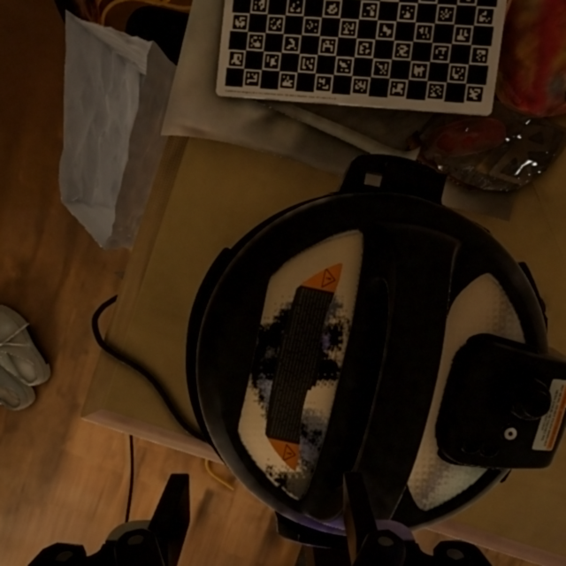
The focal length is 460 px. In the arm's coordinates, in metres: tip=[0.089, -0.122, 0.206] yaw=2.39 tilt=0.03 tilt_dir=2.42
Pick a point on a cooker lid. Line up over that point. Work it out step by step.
Cooker lid: pixel (398, 322)
Spot straight below the gripper: (268, 384)
Offset right in the picture ≈ 0.073 m
Offset up in the picture ≈ 0.053 m
Picture right, in the arm's axes = (cos(yaw), sin(yaw)) = (cos(2.39), sin(2.39)) = (-0.731, 0.683)
Picture up, in the arm's axes = (-sin(yaw), cos(yaw)) = (-0.683, -0.731)
Move = offset right * picture right + offset up * picture up = 0.073 * (-0.731, 0.683) + 0.053 * (-0.683, -0.731) = (-0.090, 0.011) m
New position = tip + move = (0.089, -0.122) + (-0.090, 0.011) = (-0.001, -0.111) m
Length of the move = sqrt((-0.090)^2 + 0.011^2) = 0.091 m
Lined up already (within 0.02 m)? 0.091 >= 0.02, so no
